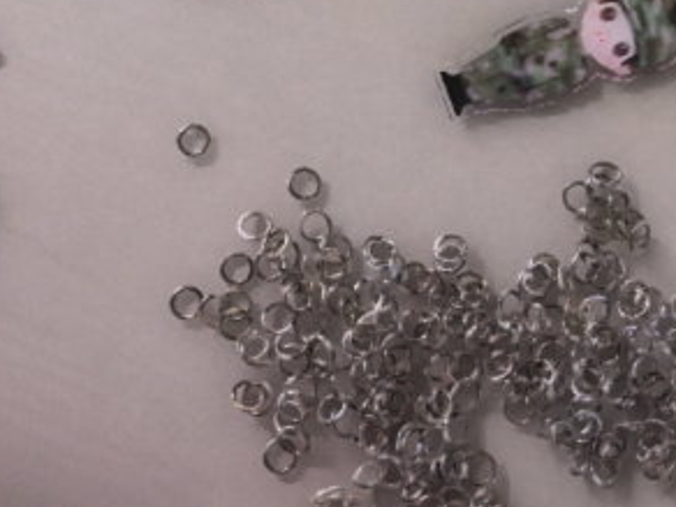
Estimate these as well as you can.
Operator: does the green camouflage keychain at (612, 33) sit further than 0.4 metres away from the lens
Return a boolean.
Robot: False
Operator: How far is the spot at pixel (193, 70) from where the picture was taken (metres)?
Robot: 0.20 metres
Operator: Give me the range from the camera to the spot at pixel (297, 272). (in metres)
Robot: 0.20 metres
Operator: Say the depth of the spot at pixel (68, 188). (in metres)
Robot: 0.20 metres
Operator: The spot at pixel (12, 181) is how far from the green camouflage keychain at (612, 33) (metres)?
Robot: 0.14 metres
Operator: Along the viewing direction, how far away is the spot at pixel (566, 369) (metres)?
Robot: 0.19 metres
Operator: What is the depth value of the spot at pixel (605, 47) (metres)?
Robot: 0.19 metres
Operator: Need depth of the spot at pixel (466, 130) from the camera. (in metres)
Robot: 0.20 metres
